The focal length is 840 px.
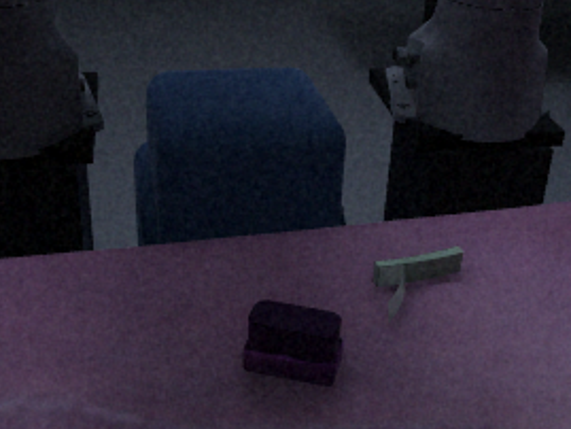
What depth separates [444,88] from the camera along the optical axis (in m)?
0.875

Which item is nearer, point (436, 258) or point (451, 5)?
point (436, 258)

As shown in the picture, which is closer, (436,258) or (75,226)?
(436,258)

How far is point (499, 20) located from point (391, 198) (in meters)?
0.284

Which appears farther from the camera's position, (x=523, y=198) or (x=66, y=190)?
(x=523, y=198)

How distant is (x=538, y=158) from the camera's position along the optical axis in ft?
2.942

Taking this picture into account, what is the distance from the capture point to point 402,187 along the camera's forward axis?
3.233ft

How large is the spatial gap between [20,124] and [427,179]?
414mm

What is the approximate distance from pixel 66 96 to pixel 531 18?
0.472 metres

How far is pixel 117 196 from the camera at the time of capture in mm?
2259

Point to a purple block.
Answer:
(277,351)

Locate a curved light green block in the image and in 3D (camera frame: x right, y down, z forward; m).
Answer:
(451, 262), at (0.134, 0.039, 0.670)

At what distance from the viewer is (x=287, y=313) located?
559 mm

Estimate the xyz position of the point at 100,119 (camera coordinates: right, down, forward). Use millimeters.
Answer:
(-187, -97, 864)

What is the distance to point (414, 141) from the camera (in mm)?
881

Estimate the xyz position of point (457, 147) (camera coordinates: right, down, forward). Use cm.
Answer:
(18.5, -7.2, 88.4)

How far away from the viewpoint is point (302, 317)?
0.556m

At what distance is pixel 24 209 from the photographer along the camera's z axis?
827 mm

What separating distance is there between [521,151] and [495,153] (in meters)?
0.030
